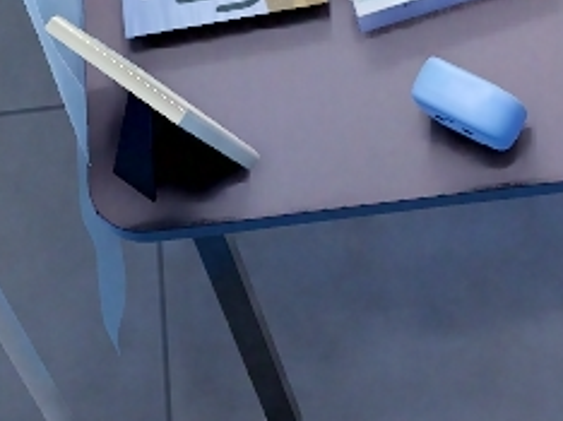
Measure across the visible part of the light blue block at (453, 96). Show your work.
Actual size ≈ 9.8 cm
Edges: (416, 78), (519, 129)
Apparent size = √((519 − 416)² + (129 − 78)²) = 115 px
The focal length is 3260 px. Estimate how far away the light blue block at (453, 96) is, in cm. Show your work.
Depth = focal length × actual size ÷ apparent size = 3260 × 9.8 ÷ 115 = 277.8 cm
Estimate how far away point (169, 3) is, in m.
2.853
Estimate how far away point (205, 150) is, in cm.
282.5
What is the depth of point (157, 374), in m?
3.526
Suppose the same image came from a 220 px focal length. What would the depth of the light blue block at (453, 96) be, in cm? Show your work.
Depth = focal length × actual size ÷ apparent size = 220 × 9.8 ÷ 115 = 18.7 cm
